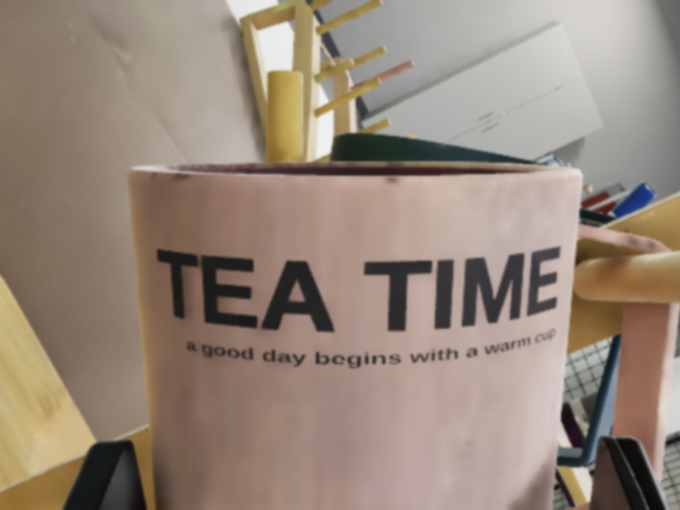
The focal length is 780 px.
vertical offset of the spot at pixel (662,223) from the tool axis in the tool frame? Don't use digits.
twenty-eight millimetres up
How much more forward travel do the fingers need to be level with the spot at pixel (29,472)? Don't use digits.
eighty-six millimetres
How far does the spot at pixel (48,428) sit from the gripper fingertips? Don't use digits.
one hundred eighty-six millimetres
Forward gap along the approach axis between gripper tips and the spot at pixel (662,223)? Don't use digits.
forty-four millimetres
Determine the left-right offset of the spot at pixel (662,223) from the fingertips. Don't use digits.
sixty-nine millimetres to the right
